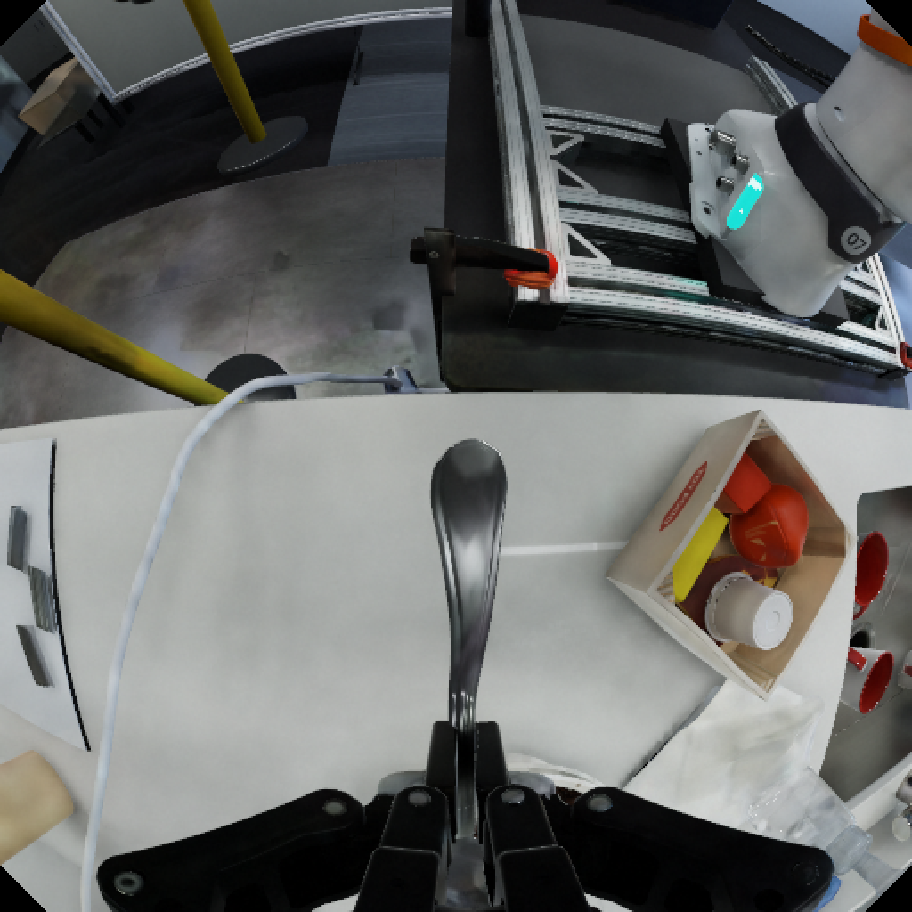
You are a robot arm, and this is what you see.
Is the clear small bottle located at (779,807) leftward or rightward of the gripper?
Pretty sure it's right.

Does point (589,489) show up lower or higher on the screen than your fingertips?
Point (589,489) is higher in the picture.

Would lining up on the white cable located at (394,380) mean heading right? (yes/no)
No

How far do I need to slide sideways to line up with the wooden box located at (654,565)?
That's 10.4 centimetres right.

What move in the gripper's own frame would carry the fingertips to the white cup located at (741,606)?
It needs 17.1 centimetres right, 1.2 centimetres up and 9.0 centimetres forward.

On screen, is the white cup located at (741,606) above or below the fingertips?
In the camera image, the white cup located at (741,606) is above the fingertips.

